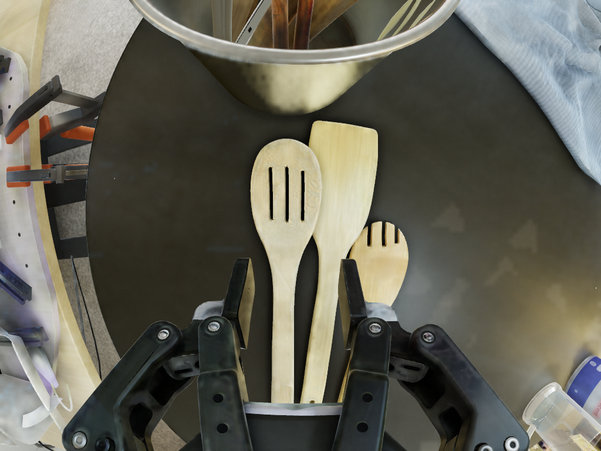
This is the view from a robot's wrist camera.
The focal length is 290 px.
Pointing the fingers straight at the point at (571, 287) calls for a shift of 40.2 cm right and 14.0 cm down.
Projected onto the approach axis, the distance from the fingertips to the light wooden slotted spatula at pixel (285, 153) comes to 12.1 cm.
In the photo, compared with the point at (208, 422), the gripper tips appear higher.
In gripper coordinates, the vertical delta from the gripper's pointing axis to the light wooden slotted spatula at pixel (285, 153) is 2.2 cm up.
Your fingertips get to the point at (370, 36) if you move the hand 5.6 cm right, 11.9 cm up and 13.0 cm forward.
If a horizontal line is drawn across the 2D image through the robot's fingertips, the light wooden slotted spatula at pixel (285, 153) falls above it.
